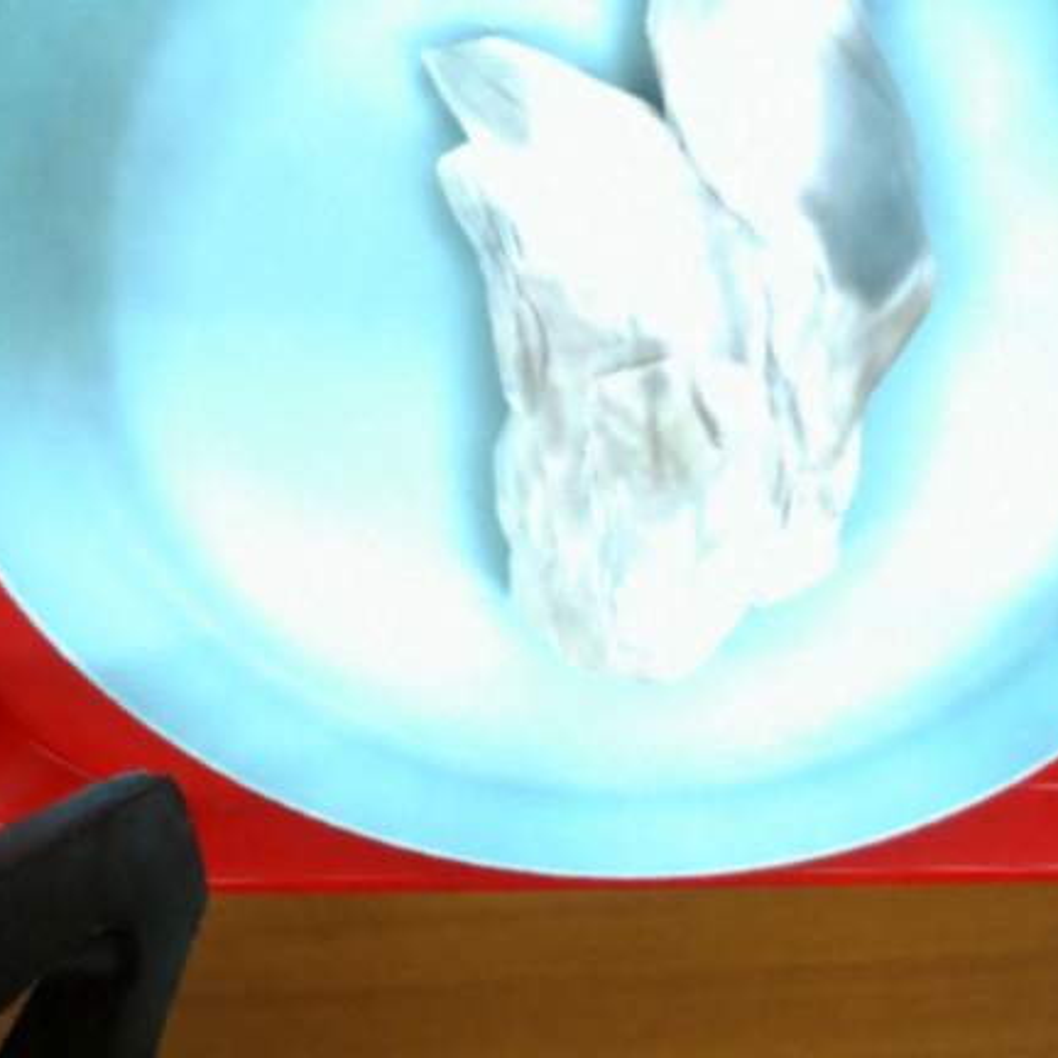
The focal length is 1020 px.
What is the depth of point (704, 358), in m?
0.132
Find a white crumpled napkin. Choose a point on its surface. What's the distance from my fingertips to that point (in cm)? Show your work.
Where the fingertips would meet: at (664, 824), depth ≈ 9.1 cm
White crumpled napkin: at (784, 241), depth ≈ 12.3 cm
Forward = object depth - fingertip depth = 12.3 - 9.1 = 3.2 cm
Right of the fingertips ≈ 1.5 cm
Down from the fingertips ≈ -6.1 cm
Straight-line distance = √(forward² + right² + down²) = √(3.2² + 1.5² + (-6.1)²) = 7.0 cm
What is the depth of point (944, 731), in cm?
19.4
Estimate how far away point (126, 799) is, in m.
0.080
